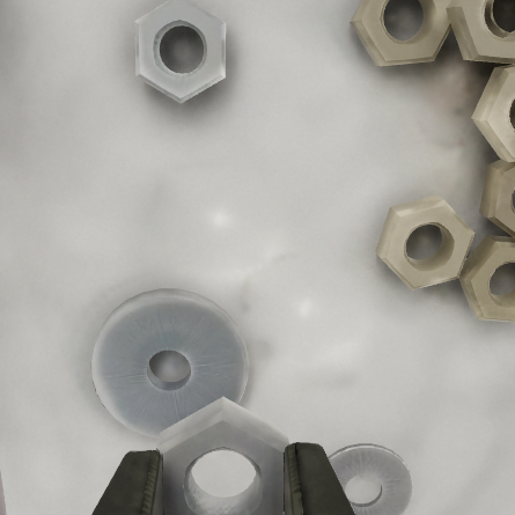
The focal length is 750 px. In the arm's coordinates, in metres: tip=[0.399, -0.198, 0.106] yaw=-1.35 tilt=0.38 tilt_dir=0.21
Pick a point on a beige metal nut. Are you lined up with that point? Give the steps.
Beige metal nut: at (499, 93)
Going straight down, the gripper lands at: (225, 307)
Offset right in the image: about 0.052 m
Offset up in the image: about 0.047 m
Image right, in the arm's axes = (cos(yaw), sin(yaw)) = (cos(-1.35), sin(-1.35)) = (0.219, -0.976)
Image up, in the arm's axes = (-sin(yaw), cos(yaw)) = (0.976, 0.219)
Move = offset right * image right + offset up * image up = 0.052 * (0.219, -0.976) + 0.047 * (0.976, 0.219) = (0.057, -0.040) m
Goal = tip + move = (0.399, -0.198) + (0.057, -0.040) = (0.456, -0.238) m
Distance to move = sqrt(0.057^2 + (-0.040)^2) = 0.070 m
Lined up (within 0.02 m)? 0.070 >= 0.02, so no
